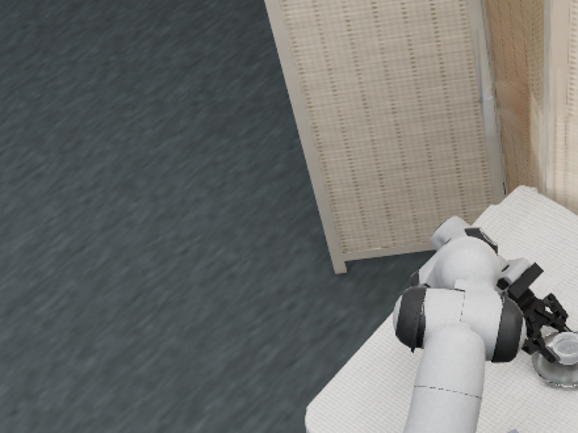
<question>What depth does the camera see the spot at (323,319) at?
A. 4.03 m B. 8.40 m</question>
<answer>A</answer>
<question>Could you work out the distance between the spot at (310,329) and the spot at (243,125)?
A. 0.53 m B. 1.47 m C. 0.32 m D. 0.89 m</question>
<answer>D</answer>
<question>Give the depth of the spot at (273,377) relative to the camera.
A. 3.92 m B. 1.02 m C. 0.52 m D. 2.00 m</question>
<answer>A</answer>
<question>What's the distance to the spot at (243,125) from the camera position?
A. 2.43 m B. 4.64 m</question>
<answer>B</answer>
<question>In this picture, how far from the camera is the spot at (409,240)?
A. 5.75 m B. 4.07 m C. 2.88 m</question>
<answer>B</answer>
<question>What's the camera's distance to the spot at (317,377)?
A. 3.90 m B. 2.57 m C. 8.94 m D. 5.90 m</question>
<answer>A</answer>
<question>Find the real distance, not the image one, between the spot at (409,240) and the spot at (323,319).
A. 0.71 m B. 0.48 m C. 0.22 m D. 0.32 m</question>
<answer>D</answer>
